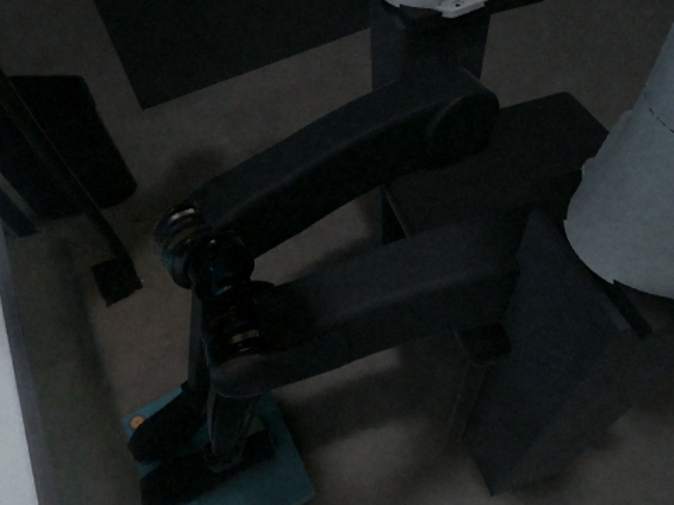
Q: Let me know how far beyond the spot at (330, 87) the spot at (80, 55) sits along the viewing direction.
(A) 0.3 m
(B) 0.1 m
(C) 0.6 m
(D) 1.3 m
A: A
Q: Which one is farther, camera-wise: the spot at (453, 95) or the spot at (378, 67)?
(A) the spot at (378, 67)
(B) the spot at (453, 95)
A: A
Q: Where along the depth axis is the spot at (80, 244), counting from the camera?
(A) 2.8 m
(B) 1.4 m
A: B
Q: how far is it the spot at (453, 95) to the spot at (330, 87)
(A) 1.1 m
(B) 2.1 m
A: A
